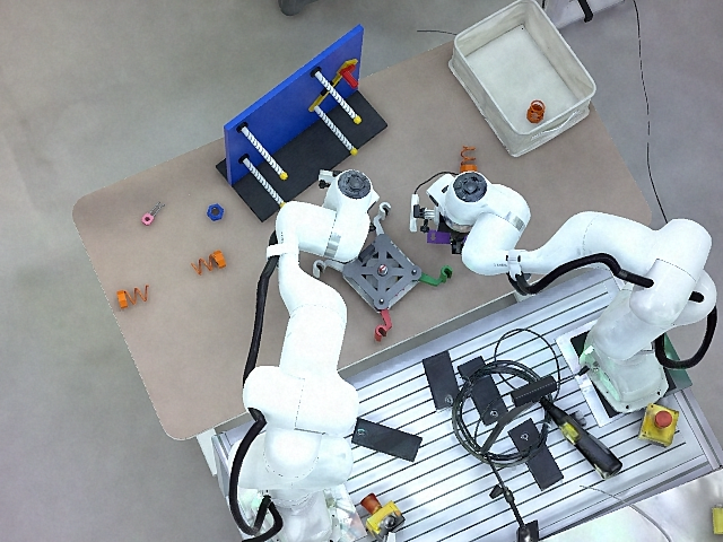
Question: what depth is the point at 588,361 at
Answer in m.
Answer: The depth of the point at 588,361 is 4.55 m.

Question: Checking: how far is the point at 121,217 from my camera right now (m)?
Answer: The range from the camera to the point at 121,217 is 4.50 m.

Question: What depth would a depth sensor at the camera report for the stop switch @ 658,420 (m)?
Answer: Measured from the camera, the stop switch @ 658,420 is 4.45 m away.

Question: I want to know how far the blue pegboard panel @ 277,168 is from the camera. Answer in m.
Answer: Along the camera's viewing axis, the blue pegboard panel @ 277,168 is 4.18 m out.

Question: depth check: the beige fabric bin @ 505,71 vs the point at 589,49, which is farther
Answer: Of the two, the beige fabric bin @ 505,71 and the point at 589,49, the farther is the point at 589,49.

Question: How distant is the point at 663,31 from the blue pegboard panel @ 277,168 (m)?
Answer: Measured in 3D, the distance from the blue pegboard panel @ 277,168 to the point at 663,31 is 1.85 m.

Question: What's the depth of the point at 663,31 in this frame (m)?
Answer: The range from the camera to the point at 663,31 is 5.64 m.

